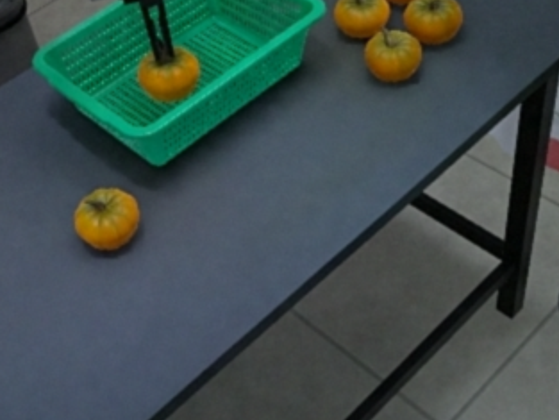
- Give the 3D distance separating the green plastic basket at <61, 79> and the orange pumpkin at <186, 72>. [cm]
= 17.8
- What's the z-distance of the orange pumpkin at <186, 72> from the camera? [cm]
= 110.5
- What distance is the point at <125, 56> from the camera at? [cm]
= 129.0
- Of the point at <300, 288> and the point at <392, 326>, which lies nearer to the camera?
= point at <300, 288>
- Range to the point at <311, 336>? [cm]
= 185.9
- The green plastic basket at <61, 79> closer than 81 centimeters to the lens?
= No.
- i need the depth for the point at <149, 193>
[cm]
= 114.2
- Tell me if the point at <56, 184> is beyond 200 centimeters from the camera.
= No.
